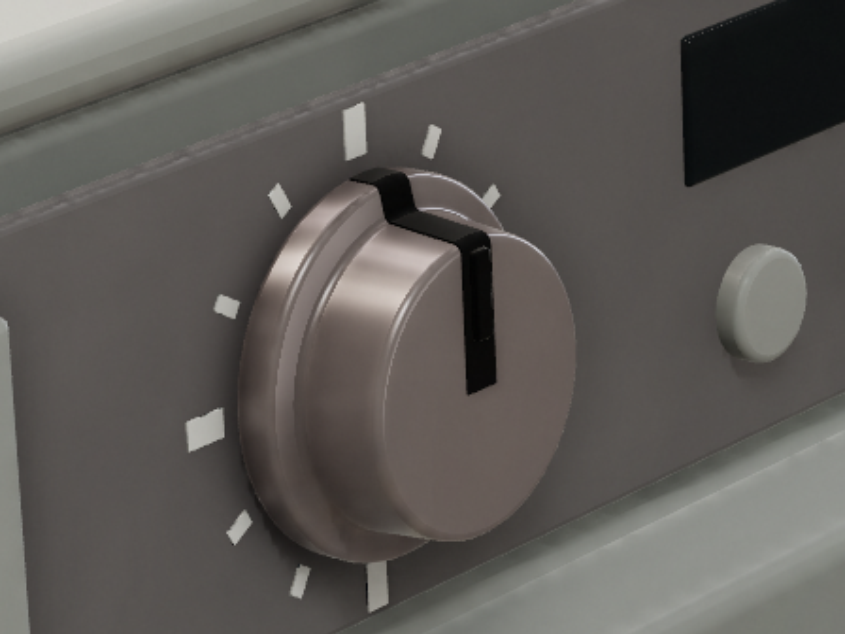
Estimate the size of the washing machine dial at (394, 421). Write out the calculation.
True size ≈ 4.9 cm
Opposite edges: (359, 561), (455, 179)
Size in pixels = √((455 - 359)² + (561 - 179)²) = 394 px
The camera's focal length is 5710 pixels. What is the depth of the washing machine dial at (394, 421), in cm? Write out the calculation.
Distance from the camera = focal length × true size / size in pixels = 5710 × 4.9 / 394 = 71.0 cm
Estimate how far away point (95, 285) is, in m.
0.670
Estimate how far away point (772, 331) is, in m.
0.767
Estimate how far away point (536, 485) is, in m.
0.741
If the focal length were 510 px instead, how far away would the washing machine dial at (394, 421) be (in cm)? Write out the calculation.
Distance from the camera = focal length × true size / size in pixels = 510 × 4.9 / 394 = 6.3 cm
